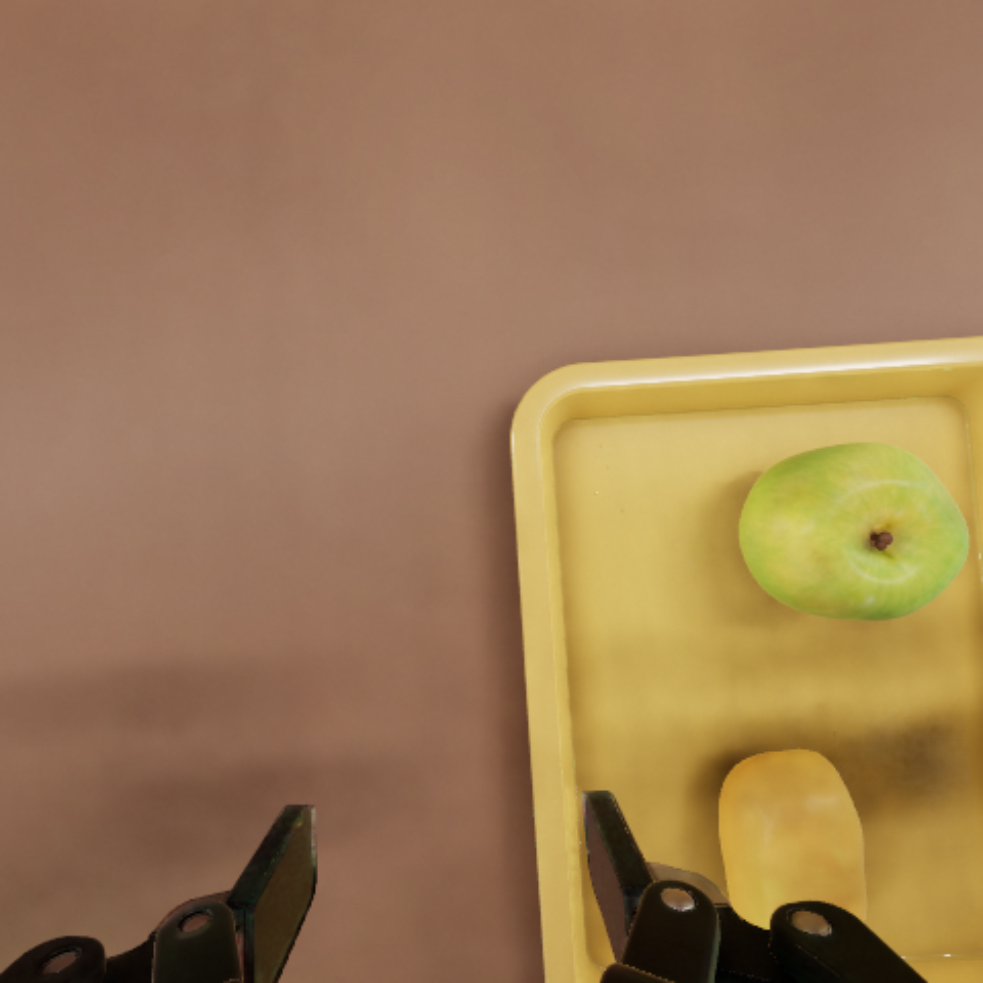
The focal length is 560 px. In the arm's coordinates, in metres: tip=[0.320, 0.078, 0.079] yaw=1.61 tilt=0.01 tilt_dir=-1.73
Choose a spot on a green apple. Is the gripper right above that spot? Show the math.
Green apple: at (891, 560)
Going straight down, the gripper lands at: (464, 660)
Offset right in the image ~ 0.182 m
Offset up in the image ~ 0.046 m
Image right, in the arm's axes = (cos(yaw), sin(yaw)) = (cos(1.61), sin(1.61)) = (-0.039, 0.999)
Image up, in the arm's axes = (-sin(yaw), cos(yaw)) = (-0.999, -0.039)
Move = offset right * image right + offset up * image up = 0.182 * (-0.039, 0.999) + 0.046 * (-0.999, -0.039) = (-0.053, 0.180) m
Goal = tip + move = (0.320, 0.078) + (-0.053, 0.180) = (0.267, 0.258) m
Distance to move = sqrt((-0.053)**2 + 0.180**2) = 0.188 m
Lined up (within 0.02 m)? 0.188 >= 0.02, so no
